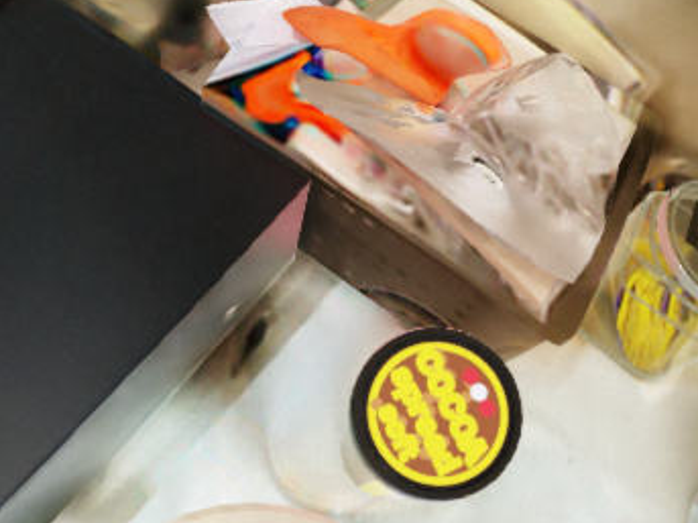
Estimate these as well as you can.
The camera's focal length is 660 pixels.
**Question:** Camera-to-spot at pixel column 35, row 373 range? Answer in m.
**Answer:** ~0.311 metres

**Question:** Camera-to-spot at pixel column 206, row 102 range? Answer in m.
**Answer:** ~0.394 metres

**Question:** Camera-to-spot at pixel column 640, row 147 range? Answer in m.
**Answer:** ~0.433 metres

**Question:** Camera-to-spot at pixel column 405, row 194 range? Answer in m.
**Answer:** ~0.382 metres

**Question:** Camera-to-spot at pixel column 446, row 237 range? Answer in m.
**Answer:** ~0.373 metres

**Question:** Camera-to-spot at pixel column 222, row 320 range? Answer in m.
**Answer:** ~0.419 metres

